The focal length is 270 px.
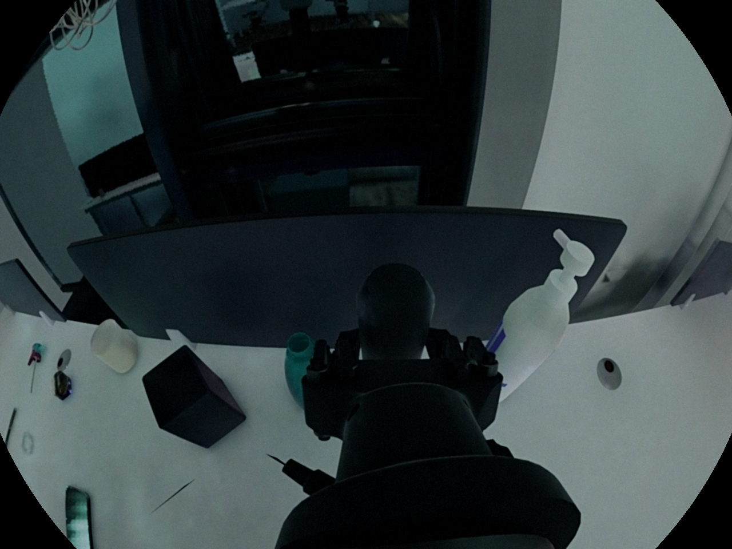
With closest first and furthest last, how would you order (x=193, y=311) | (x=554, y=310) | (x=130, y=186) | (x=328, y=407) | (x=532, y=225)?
(x=328, y=407) → (x=554, y=310) → (x=532, y=225) → (x=193, y=311) → (x=130, y=186)

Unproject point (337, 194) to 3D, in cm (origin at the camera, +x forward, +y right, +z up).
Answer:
(81.7, -8.9, 24.7)

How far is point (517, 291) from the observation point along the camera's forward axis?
0.312m

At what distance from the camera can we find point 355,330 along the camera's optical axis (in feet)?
0.662

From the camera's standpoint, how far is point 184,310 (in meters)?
0.337

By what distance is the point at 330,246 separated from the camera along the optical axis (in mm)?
259

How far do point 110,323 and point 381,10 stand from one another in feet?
3.225

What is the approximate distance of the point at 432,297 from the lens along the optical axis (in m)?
0.171

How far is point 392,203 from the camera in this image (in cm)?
85.6

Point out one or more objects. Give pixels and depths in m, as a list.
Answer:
- white cup (123,355): 0.354 m
- dark bottle (394,331): 0.160 m
- white pump bottle (520,326): 0.232 m
- black box (193,388): 0.336 m
- grey divider panel (56,311): 0.383 m

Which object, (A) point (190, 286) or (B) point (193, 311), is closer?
(A) point (190, 286)

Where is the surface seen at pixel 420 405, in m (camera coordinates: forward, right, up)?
(0.072, 0.016, -0.038)

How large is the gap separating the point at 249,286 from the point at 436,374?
9.80 inches

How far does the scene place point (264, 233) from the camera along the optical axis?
0.245 metres

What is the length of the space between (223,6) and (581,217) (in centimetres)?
92.7

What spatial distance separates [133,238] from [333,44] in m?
0.717

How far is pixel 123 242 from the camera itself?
0.242 meters

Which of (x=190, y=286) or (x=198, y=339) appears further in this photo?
(x=198, y=339)
